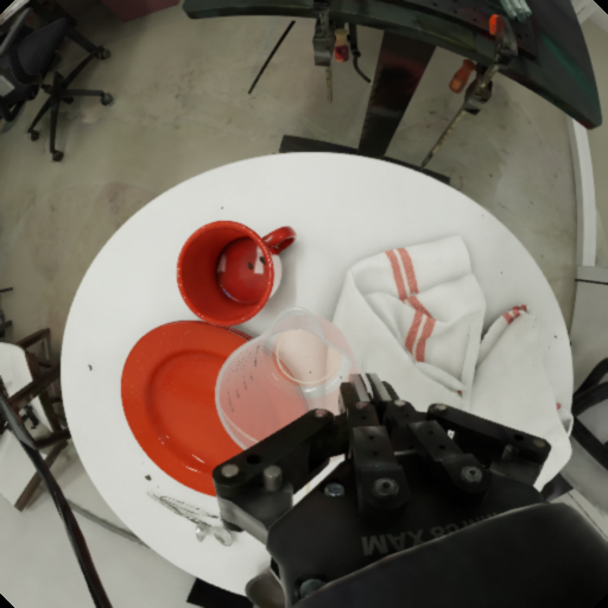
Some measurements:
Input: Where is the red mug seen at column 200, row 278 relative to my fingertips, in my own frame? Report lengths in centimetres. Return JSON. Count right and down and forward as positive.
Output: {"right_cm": -13.9, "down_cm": -5.6, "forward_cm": 12.8}
